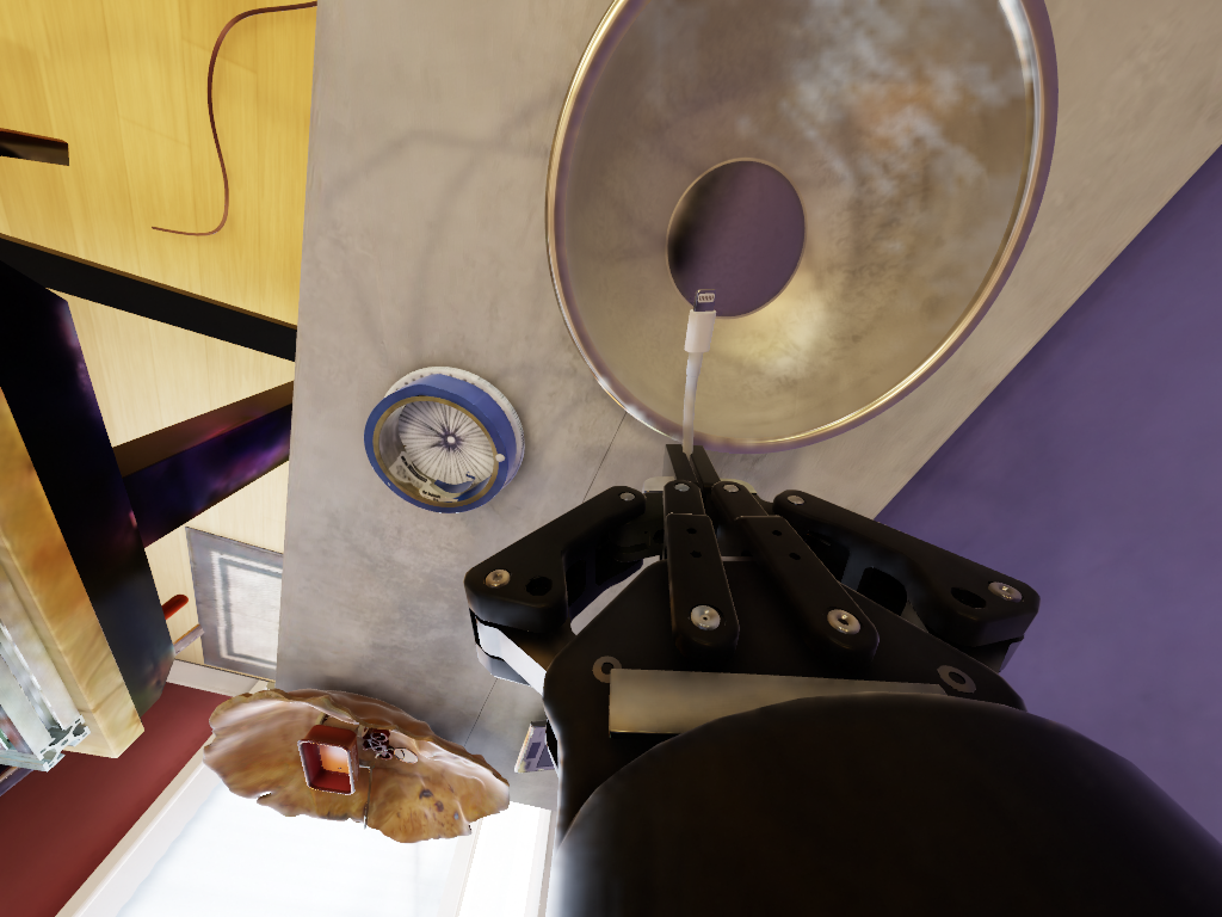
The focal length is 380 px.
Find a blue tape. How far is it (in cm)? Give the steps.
Pixel: (393, 467)
Endpoints: (391, 393), (494, 496)
Span in the image = √((494 − 391)² + (496 − 393)²) = 146 px
Actual span ≈ 9.2 cm
Distance from the camera = focal length × actual span ÷ span in the image = 380 × 9.2 ÷ 146 = 23.9 cm
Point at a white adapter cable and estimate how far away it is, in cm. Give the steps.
Pixel: (702, 339)
Endpoints: (683, 425), (706, 289)
Span in the image = √((706 − 683)² + (425 − 289)²) = 138 px
Actual span ≈ 4.9 cm
Distance from the camera = focal length × actual span ÷ span in the image = 380 × 4.9 ÷ 138 = 13.5 cm
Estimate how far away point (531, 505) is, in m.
0.312
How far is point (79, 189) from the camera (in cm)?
85.6
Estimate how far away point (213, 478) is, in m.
0.494
